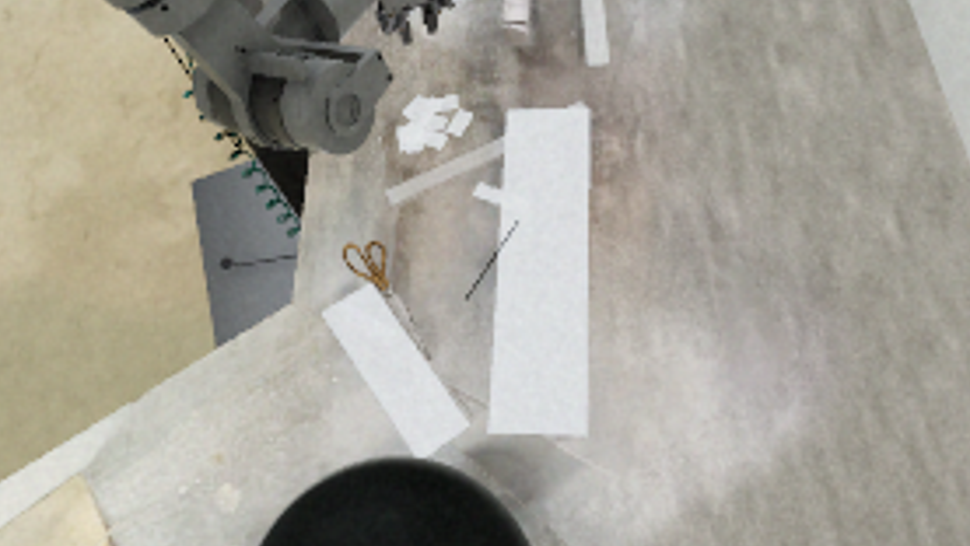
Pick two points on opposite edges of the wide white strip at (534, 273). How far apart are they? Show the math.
Physical span ≈ 11.6 cm
Endpoints: (497, 273), (587, 273)
Span in pixels = 587 - 497 = 90 px
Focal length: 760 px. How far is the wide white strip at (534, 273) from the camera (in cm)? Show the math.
Depth = focal length × physical span / span in pixels = 760 × 11.6 / 90 = 98.0 cm
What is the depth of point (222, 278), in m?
1.660
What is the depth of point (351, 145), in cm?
55.2
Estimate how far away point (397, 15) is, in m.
0.998
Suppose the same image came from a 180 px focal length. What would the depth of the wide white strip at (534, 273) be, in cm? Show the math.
Depth = focal length × physical span / span in pixels = 180 × 11.6 / 90 = 23.2 cm
